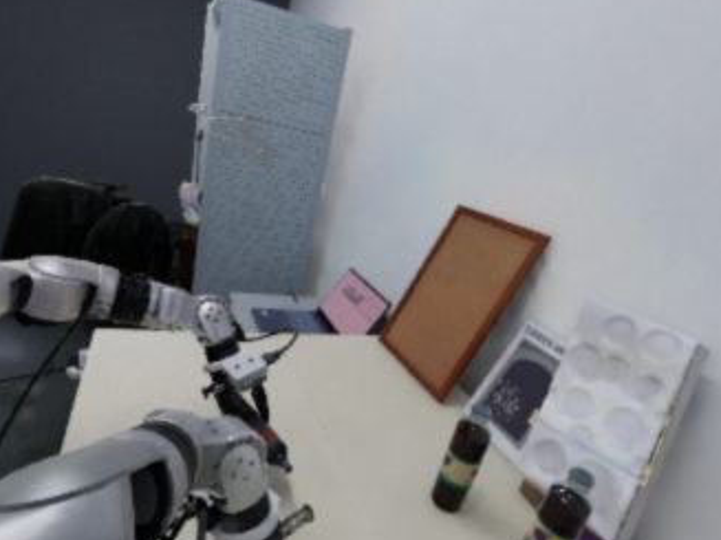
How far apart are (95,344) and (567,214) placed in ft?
3.213

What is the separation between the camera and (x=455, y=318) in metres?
0.983

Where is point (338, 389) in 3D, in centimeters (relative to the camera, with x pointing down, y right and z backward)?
(26.1, -5.2, -88.2)

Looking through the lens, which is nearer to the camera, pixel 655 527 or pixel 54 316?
pixel 54 316

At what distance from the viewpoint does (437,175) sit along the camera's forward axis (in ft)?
4.180

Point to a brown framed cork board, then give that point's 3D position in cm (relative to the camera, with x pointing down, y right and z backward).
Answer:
(428,331), at (15.9, 16.2, -103.0)

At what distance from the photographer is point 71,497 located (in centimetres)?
17.2

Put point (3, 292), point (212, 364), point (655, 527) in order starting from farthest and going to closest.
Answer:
point (655, 527) → point (212, 364) → point (3, 292)

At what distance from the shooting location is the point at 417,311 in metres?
1.087

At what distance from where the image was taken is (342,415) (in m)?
0.797

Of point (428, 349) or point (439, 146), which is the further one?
point (439, 146)

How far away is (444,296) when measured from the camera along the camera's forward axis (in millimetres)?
1038

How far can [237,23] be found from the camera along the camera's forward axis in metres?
1.604

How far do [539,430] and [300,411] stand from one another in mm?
418

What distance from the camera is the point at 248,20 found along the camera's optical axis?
161.2 centimetres

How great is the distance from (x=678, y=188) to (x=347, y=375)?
693 mm

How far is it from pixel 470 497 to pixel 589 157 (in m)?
0.655

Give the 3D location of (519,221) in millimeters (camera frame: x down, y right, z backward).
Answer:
(-100, 351, -969)

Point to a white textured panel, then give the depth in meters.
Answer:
(651, 378), 0.595 meters
